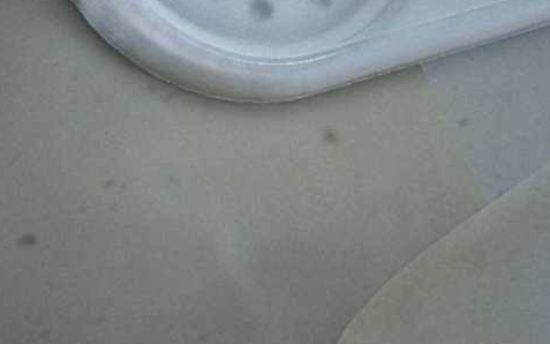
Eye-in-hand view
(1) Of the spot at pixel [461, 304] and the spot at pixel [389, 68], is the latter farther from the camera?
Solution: yes
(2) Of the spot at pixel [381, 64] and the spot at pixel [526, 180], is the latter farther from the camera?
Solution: no
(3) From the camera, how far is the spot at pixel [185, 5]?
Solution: 20.1 cm
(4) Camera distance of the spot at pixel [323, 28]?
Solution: 20.8 cm
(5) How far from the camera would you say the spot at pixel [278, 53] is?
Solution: 19.7 cm
